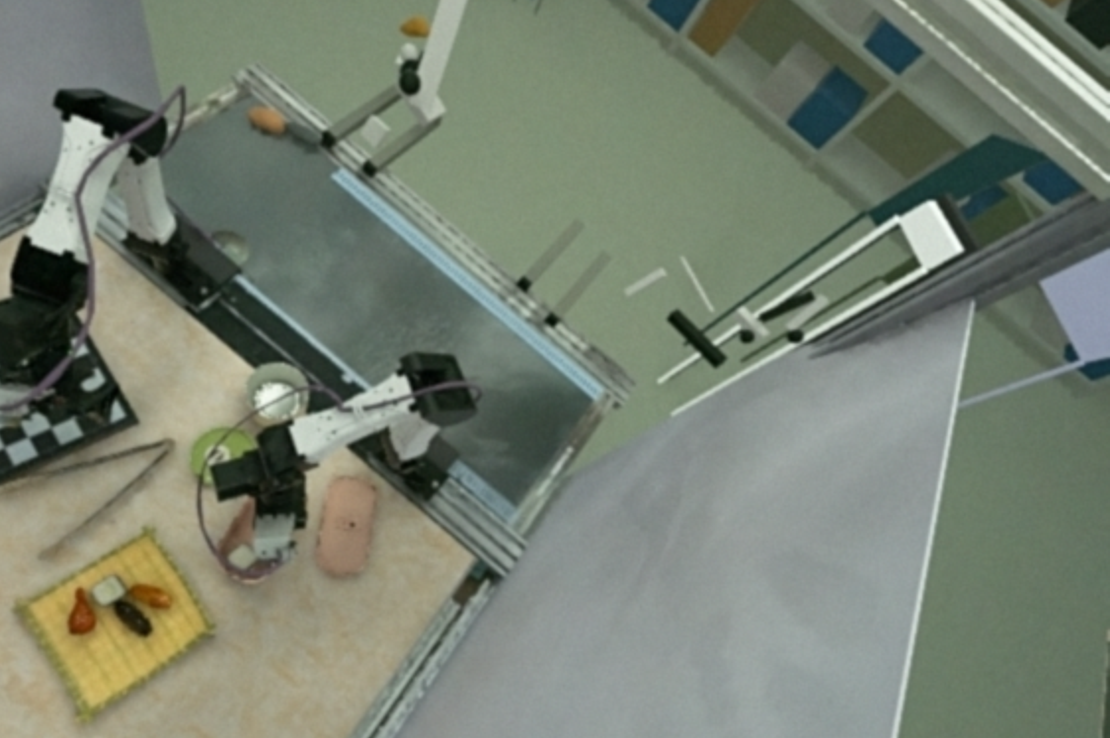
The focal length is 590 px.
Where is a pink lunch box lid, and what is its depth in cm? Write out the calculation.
Position in the image: (332, 557)
Opposite edges: (338, 576), (354, 475)
Size in pixels = sqrt((354 - 338)^2 + (576 - 475)^2) = 102 px
Actual size ≈ 19.2 cm
Distance = focal length * actual size / size in pixels = 590 * 19.2 / 102 = 111.1 cm
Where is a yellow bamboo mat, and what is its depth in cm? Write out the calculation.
Position in the image: (101, 658)
Opposite edges: (82, 566), (150, 678)
Size in pixels = sqrt((150 - 82)^2 + (678 - 566)^2) = 131 px
Actual size ≈ 21.6 cm
Distance = focal length * actual size / size in pixels = 590 * 21.6 / 131 = 97.3 cm
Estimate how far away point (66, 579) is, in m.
0.96
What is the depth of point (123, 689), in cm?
92.9
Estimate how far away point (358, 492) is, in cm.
116.0
